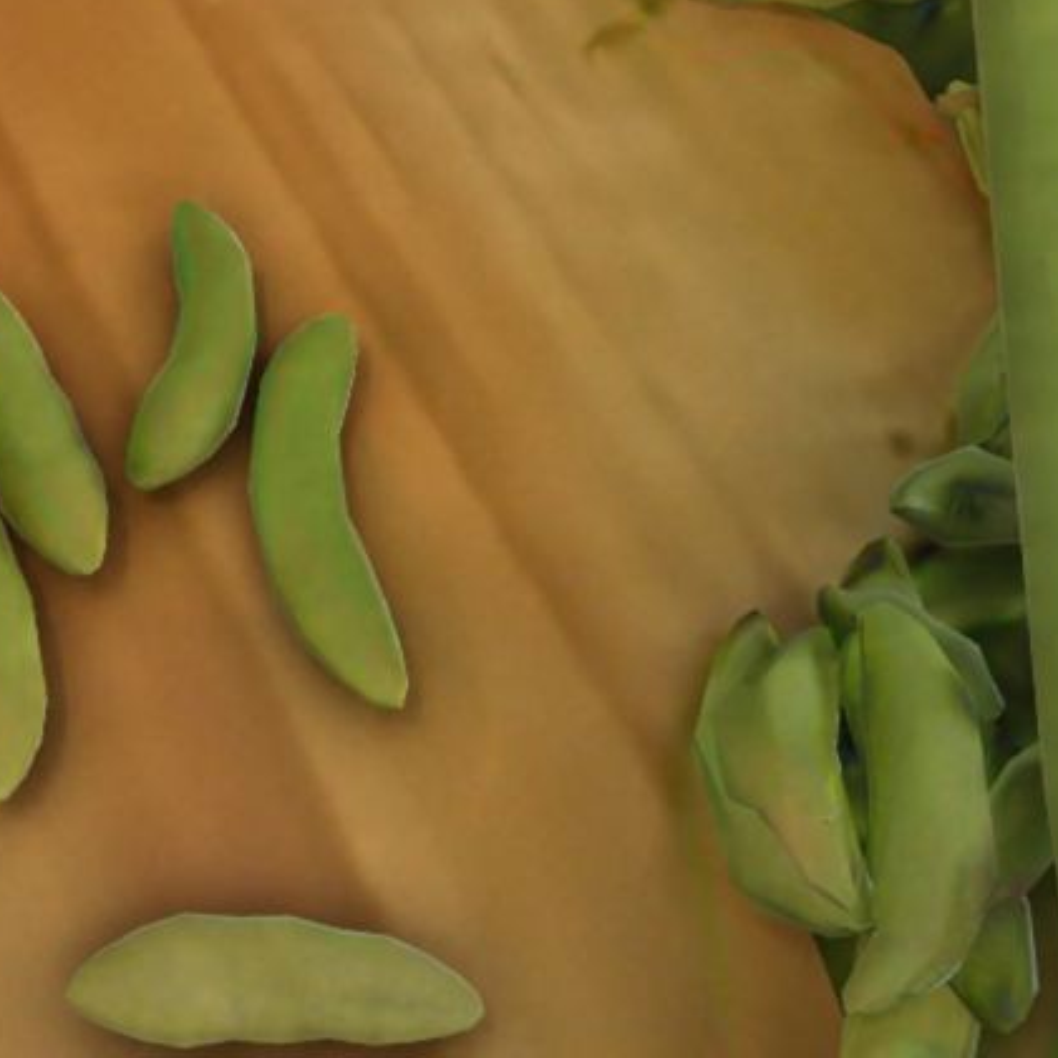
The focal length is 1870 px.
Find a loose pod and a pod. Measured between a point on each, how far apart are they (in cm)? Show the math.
Loose pod: at (260, 991), depth ≈ 18.7 cm
Pod: at (323, 369), depth ≈ 23.9 cm
Gap in the image plane ≈ 6.5 cm
Depth gap = 23.9 - 18.7 = 5.2 cm
Distance = sqrt(gap in the image plane^2 + depth gap^2) = sqrt(6.5^2 + 5.2^2) = 8.3 cm
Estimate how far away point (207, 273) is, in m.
0.248
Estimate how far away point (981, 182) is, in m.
0.285
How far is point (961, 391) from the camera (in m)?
0.253
